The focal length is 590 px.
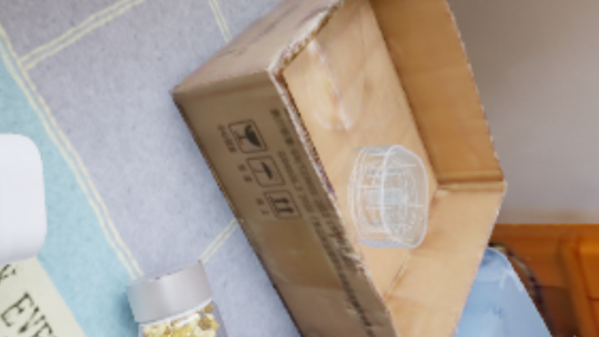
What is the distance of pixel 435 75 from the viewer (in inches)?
21.20

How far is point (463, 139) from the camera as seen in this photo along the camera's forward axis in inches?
22.26

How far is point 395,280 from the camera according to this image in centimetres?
51.0

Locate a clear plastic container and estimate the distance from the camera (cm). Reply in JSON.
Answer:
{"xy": [386, 197], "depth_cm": 43.8}

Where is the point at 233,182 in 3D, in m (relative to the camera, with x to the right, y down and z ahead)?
(-0.041, 0.008, 0.358)

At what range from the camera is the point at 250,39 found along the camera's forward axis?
36.2 centimetres

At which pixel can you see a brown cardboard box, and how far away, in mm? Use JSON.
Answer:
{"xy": [357, 47], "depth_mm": 494}

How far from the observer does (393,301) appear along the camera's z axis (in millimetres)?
490

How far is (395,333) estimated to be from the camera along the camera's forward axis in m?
0.375

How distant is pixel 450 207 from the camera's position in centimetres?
57.2

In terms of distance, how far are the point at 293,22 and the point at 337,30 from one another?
4.83 inches

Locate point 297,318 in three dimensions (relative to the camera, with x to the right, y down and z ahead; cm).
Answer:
(-0.4, 10.1, 41.4)

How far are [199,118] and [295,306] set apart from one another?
5.82 inches

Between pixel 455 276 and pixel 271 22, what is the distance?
250 millimetres

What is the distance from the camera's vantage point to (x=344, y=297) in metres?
0.375

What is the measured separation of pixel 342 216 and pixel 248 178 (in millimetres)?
58
